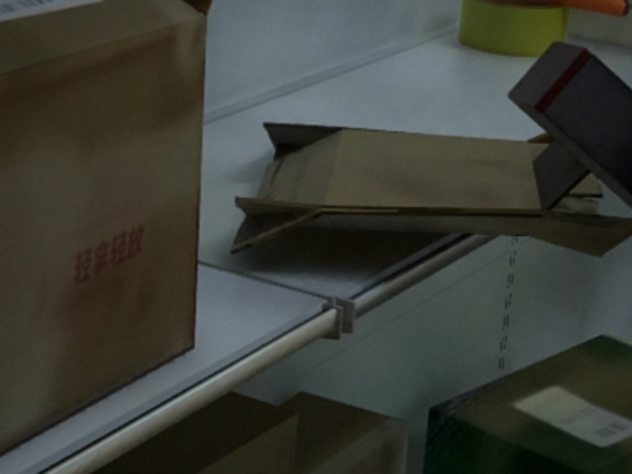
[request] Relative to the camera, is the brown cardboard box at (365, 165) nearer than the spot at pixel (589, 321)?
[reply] Yes
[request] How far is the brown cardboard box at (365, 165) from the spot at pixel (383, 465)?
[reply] 48 centimetres
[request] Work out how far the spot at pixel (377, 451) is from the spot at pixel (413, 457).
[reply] 37 centimetres
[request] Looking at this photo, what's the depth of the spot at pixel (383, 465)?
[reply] 172 centimetres
